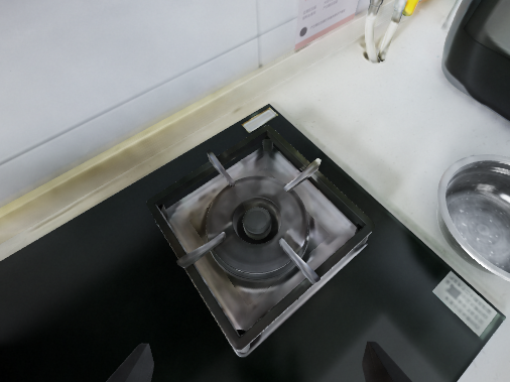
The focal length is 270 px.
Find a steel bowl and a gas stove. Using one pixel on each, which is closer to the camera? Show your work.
Steel bowl: pixel (502, 222), depth ~ 37.9 cm
Gas stove: pixel (157, 208), depth ~ 33.9 cm
Comparison: 33.9 < 37.9
Closer: gas stove
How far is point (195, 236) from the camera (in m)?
0.372
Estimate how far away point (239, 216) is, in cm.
37.6
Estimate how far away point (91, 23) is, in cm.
28.9
